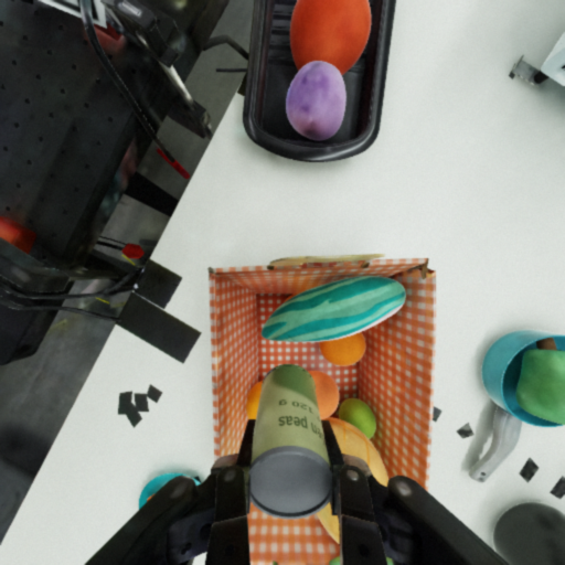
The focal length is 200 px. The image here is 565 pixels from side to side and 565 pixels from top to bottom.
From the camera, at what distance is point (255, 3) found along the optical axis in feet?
0.706

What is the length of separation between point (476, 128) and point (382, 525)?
15.28 inches

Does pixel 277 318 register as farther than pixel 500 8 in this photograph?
No

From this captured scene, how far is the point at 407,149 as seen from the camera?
0.813 ft

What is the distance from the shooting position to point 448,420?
0.866 ft

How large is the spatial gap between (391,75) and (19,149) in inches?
16.54

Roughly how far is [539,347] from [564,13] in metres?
0.401

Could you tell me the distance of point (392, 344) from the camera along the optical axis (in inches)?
7.65

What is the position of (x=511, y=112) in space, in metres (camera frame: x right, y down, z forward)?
(0.283, -0.210, 0.243)

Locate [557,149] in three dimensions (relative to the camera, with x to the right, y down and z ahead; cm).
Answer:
(34.1, -16.5, 24.4)

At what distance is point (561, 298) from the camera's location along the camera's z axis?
0.253 metres

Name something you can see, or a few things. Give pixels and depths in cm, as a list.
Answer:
- purple plush fruit (310, 88): 18.0 cm
- green striped watermelon slice (320, 310): 15.2 cm

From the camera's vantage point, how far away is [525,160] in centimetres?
24.6

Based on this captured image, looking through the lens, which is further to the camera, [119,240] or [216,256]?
[119,240]

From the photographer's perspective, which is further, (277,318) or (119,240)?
(119,240)

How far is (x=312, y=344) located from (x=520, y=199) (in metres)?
0.319

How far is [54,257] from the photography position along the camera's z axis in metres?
0.204

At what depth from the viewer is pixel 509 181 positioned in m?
0.247
